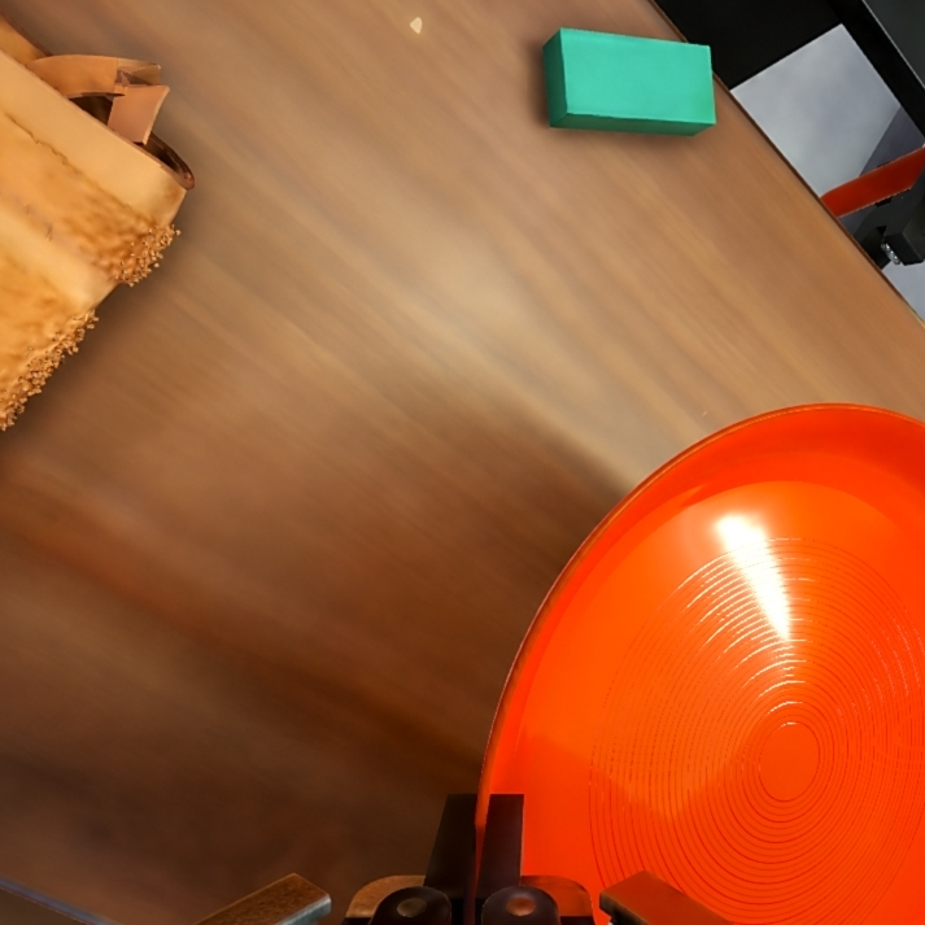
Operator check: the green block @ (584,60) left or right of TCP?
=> right
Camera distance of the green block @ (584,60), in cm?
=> 26
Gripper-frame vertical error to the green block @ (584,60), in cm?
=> up: 21
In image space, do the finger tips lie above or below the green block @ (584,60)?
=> below
